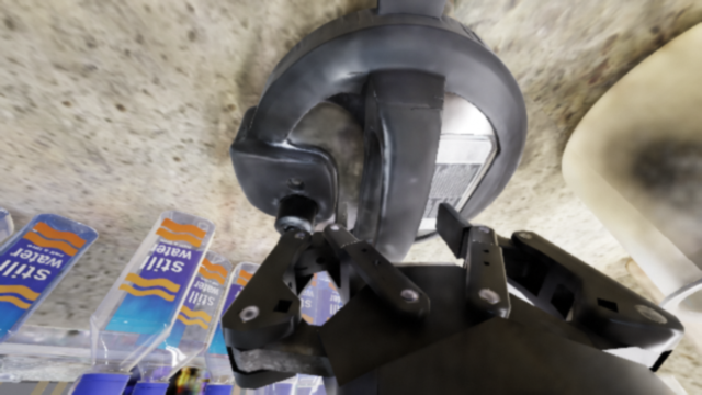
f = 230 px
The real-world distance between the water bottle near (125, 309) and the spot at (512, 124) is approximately 344 mm.
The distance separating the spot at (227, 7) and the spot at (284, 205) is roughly 130 mm.
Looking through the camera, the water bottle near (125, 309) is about 205 mm away.
